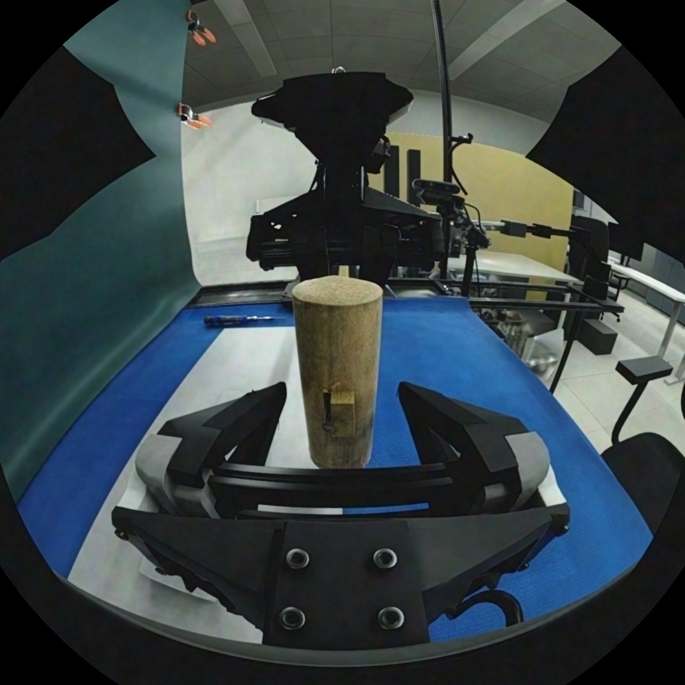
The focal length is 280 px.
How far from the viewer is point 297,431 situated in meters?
0.270

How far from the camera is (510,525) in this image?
5.4 cm

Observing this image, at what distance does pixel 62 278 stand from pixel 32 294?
0.066m

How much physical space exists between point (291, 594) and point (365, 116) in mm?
180

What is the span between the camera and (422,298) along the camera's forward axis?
0.603m

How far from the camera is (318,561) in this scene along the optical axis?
0.134 feet

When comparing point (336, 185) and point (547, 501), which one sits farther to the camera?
point (336, 185)

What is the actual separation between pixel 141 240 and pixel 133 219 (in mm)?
53

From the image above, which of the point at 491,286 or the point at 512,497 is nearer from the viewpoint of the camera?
the point at 512,497

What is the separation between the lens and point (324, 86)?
0.343 ft

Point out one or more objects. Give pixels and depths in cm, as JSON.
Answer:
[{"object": "wooden hammer", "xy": [334, 417], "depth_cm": 13.3}, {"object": "screwdriver", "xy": [221, 320], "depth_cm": 53.3}]

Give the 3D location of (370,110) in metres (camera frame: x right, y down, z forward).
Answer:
(0.015, -0.120, 0.111)

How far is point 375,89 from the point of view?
0.104 meters

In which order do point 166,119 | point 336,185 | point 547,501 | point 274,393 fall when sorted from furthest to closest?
point 166,119, point 336,185, point 274,393, point 547,501

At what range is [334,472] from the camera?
0.084m

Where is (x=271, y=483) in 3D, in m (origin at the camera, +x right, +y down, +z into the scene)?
(-0.022, 0.044, 0.079)

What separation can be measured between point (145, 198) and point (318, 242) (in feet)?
1.860

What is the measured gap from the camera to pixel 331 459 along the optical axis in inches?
6.42
